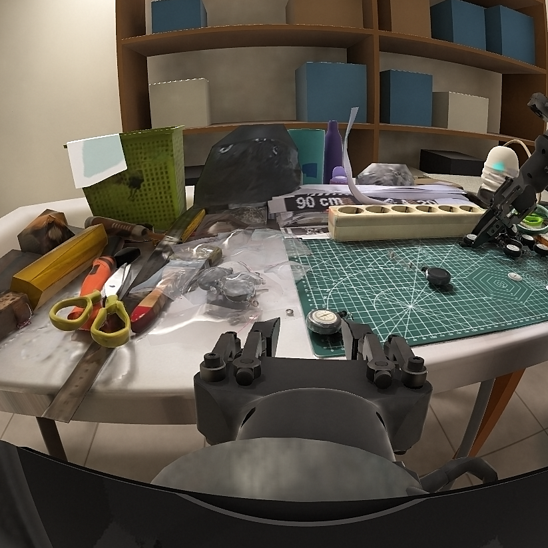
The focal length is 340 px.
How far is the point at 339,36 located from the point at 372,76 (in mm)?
227

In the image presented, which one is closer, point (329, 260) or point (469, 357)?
point (469, 357)

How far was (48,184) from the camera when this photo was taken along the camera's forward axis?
62.21 inches

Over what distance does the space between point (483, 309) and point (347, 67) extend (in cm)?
121.5

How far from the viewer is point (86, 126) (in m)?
1.471

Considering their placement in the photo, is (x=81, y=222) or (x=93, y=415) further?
(x=81, y=222)

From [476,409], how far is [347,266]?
0.373 metres

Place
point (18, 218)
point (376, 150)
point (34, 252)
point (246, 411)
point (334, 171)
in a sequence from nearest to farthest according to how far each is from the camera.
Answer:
point (246, 411), point (34, 252), point (334, 171), point (18, 218), point (376, 150)

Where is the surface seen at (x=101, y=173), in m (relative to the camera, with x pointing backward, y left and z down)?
(-0.510, 0.291, -0.168)

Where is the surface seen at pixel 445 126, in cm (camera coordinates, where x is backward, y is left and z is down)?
(-136.8, -81.4, -68.2)

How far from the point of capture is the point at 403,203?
1.871ft

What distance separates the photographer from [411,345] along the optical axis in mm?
289

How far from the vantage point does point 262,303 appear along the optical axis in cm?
36.5

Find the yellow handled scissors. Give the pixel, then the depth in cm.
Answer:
(86, 300), 29.5 cm

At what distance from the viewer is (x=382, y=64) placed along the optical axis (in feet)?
4.786

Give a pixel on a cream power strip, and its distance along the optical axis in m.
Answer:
(443, 217), 0.496 m

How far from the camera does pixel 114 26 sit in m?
1.249

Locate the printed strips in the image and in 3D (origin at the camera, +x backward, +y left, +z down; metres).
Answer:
(301, 200), at (-0.553, -0.046, -0.120)

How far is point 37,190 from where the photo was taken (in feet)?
5.201

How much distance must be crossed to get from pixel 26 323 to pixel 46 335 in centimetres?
4.4

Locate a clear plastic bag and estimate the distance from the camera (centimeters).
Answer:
[234,240], 48.4 centimeters
